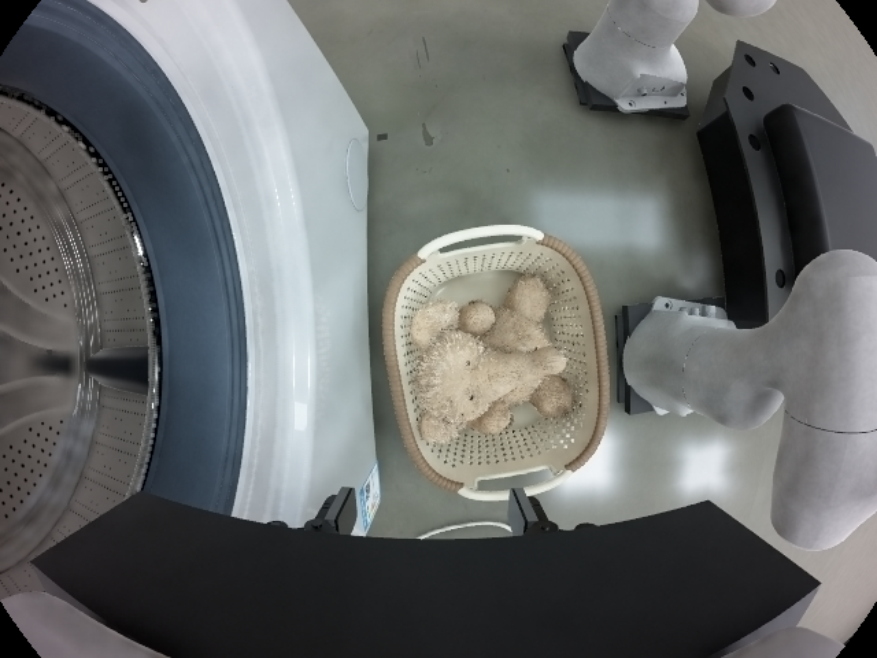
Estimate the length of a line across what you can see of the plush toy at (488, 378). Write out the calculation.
Actual size ~ 16.4 cm
Opposite edges: (469, 301), (502, 430)
Size in pixels = sqrt((502 - 469)**2 + (430 - 301)**2) = 133 px
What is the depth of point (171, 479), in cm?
18.8
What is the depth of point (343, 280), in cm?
39.0
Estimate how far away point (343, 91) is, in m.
0.353
